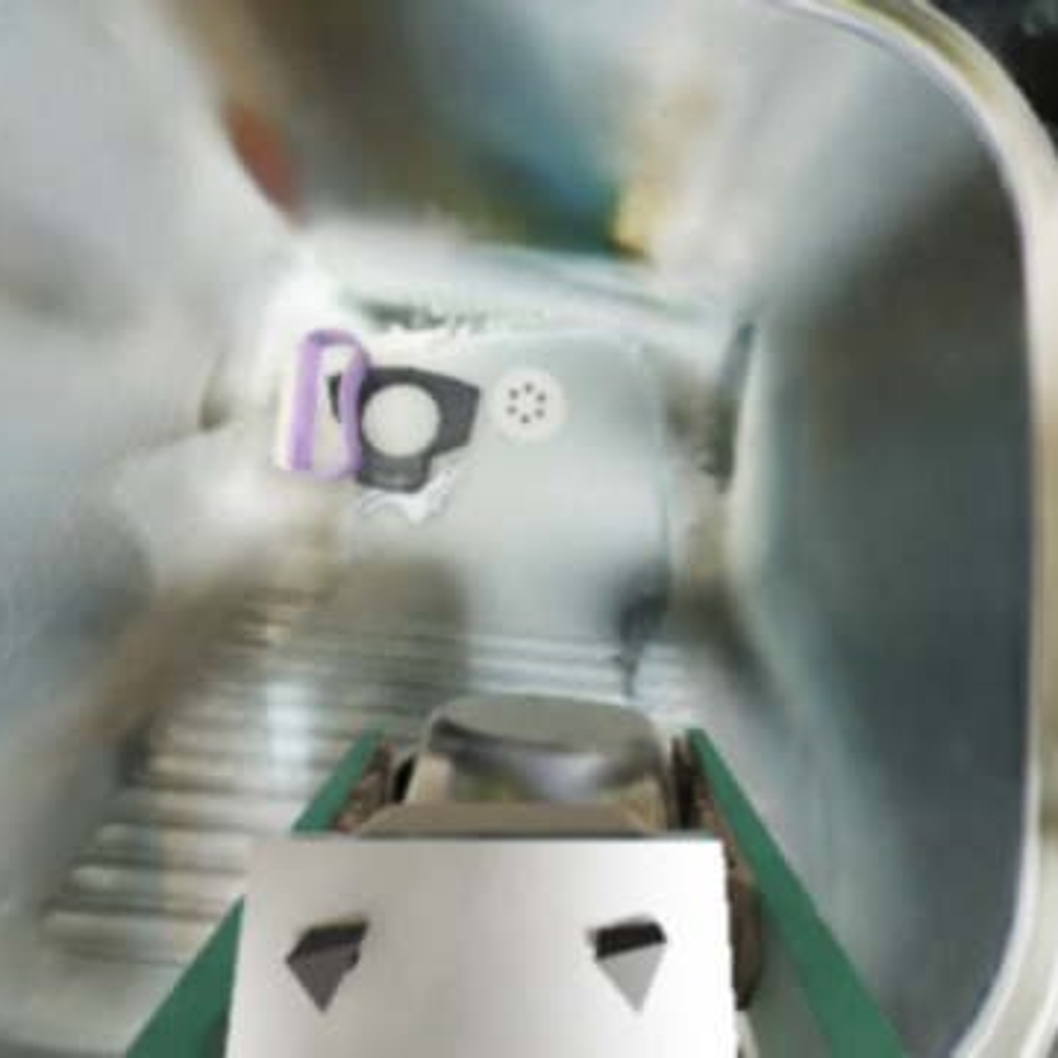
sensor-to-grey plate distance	0.379 meters
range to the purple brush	0.367 meters
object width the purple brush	0.048 meters
